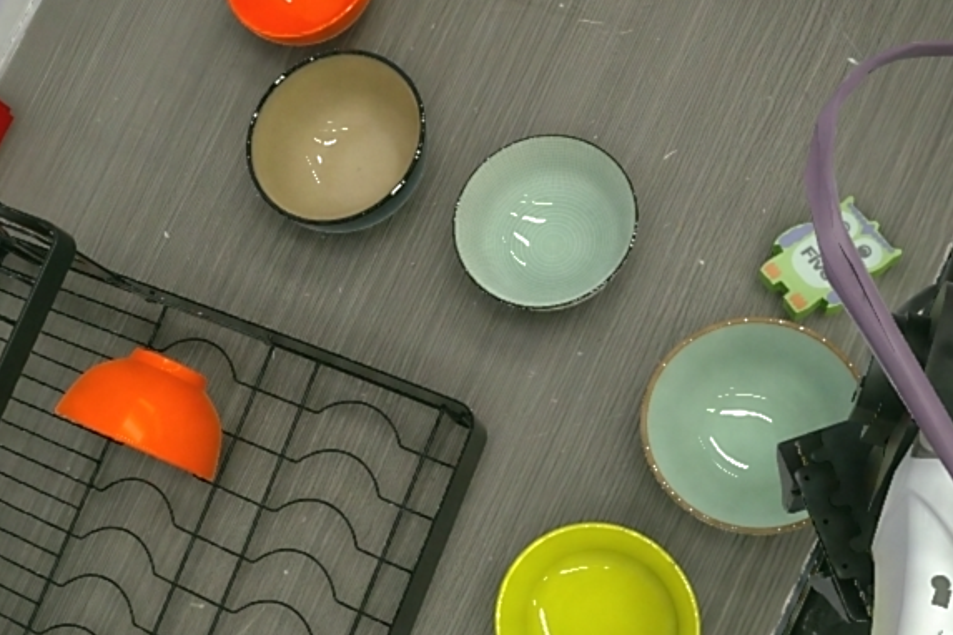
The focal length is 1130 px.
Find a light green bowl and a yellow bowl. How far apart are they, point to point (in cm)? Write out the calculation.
Light green bowl: at (571, 213), depth ≈ 73.6 cm
Yellow bowl: at (621, 602), depth ≈ 67.4 cm
Gap across the image ≈ 24.0 cm
Depth gap = 73.6 - 67.4 = 6.2 cm
Straight-line distance = sqrt(gap across the image^2 + depth gap^2) = sqrt(24.0^2 + 6.2^2) = 24.8 cm
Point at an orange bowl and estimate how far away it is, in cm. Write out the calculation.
Pixel: (132, 413)
Edges: (85, 374), (221, 433)
Apparent size = sqrt((221 - 85)^2 + (433 - 374)^2) = 148 px
Actual size ≈ 9.3 cm
Depth = focal length * actual size / apparent size = 1130 * 9.3 / 148 = 71.0 cm
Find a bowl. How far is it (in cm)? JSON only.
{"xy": [351, 140], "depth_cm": 80.0}
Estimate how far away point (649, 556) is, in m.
0.651
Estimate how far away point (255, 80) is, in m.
0.850
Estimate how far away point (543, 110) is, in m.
0.774
